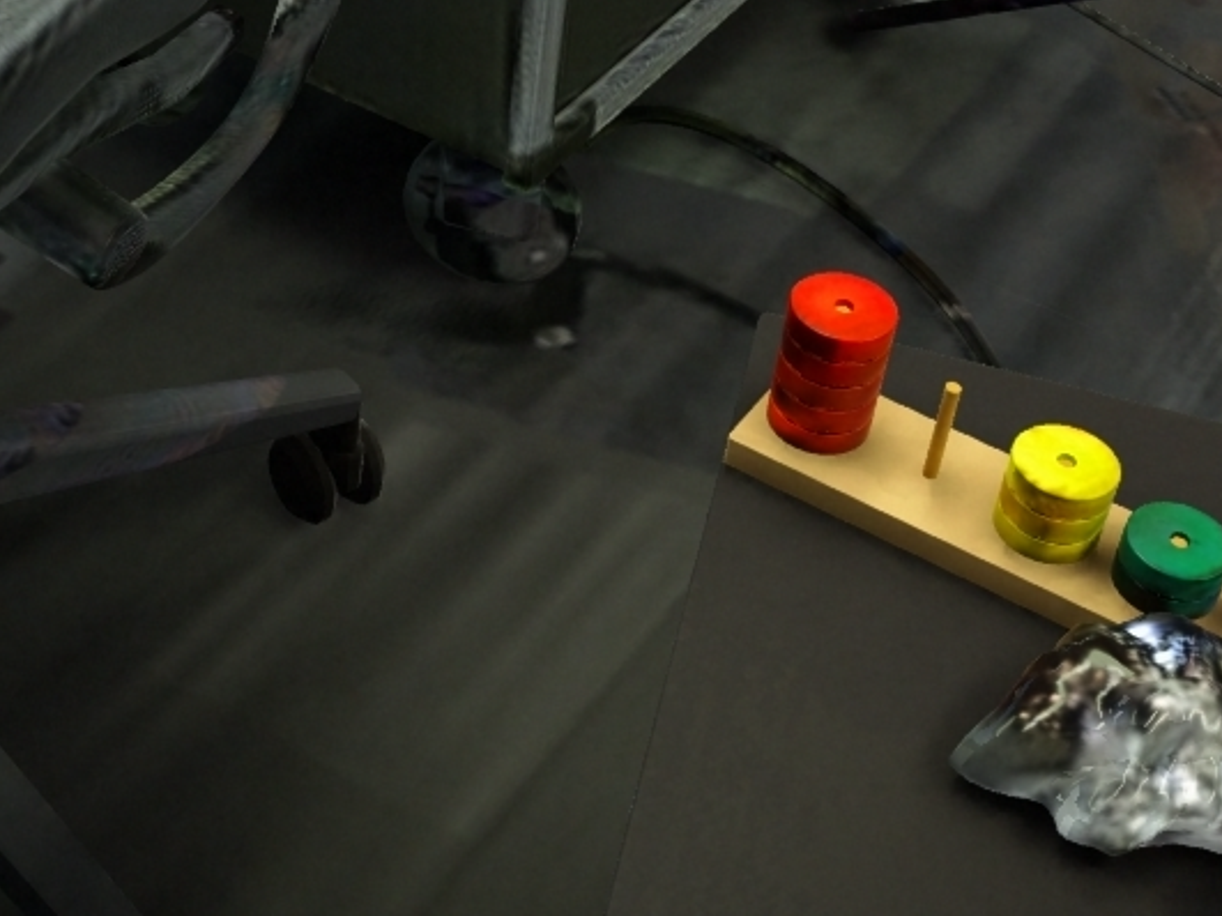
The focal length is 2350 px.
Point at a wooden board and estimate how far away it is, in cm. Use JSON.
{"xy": [946, 512], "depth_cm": 78.0}
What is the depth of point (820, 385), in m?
0.77
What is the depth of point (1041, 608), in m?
0.76
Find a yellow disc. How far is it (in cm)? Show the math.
Position in the image: (1039, 449)
Edges: (1010, 454), (1115, 490)
Size in the image = sqrt((1115 - 1010)**2 + (490 - 454)**2) = 111 px
True size ~ 3.5 cm
Distance = focal length * true size / size in the image = 2350 * 3.5 / 111 = 74.1 cm
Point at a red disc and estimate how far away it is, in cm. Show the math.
Position in the image: (857, 339)
Edges: (787, 304), (894, 331)
Size in the image = sqrt((894 - 787)**2 + (331 - 304)**2) = 110 px
True size ~ 3.6 cm
Distance = focal length * true size / size in the image = 2350 * 3.6 / 110 = 76.9 cm
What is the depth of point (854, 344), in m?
0.76
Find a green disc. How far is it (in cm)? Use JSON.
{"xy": [1207, 560], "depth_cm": 75.1}
